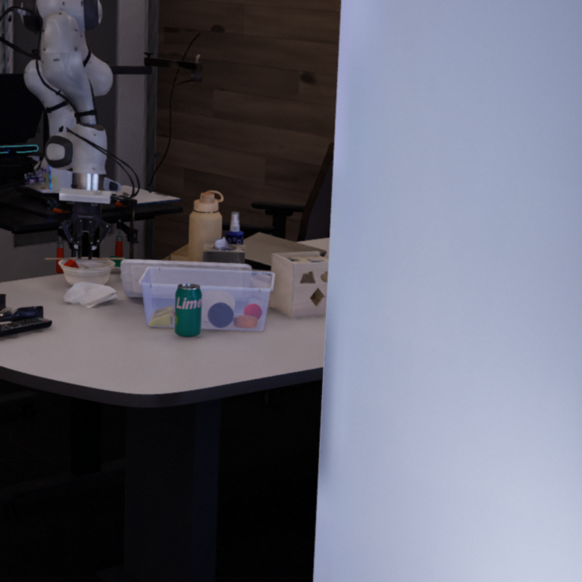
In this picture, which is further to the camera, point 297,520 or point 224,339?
point 297,520

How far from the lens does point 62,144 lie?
3.82 meters

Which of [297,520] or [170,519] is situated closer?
[170,519]

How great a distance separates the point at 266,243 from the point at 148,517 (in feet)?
3.28

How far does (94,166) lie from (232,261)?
0.44 m

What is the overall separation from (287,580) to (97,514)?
0.70m

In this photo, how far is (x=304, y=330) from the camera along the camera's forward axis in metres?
3.58

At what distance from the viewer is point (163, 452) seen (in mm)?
3716

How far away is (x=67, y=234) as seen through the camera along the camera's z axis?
3854 mm

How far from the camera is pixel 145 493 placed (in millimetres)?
3800

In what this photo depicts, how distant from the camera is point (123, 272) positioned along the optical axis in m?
3.74

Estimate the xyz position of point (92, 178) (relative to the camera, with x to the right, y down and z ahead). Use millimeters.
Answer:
(-519, -295, 3809)

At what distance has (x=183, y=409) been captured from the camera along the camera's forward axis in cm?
362.6

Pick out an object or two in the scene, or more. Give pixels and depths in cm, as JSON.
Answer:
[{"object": "black remote control", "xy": [7, 330], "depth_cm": 338.8}, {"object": "white crumpled tissue", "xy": [79, 290], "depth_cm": 377.1}, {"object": "white tub lid", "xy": [133, 273], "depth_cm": 373.2}, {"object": "green soda can", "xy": [183, 322], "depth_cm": 345.1}]

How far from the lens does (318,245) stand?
466.8cm

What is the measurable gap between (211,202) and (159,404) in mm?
1050

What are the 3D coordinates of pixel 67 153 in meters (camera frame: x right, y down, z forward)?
(-0.586, -0.361, 3.819)

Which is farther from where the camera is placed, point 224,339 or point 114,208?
point 114,208
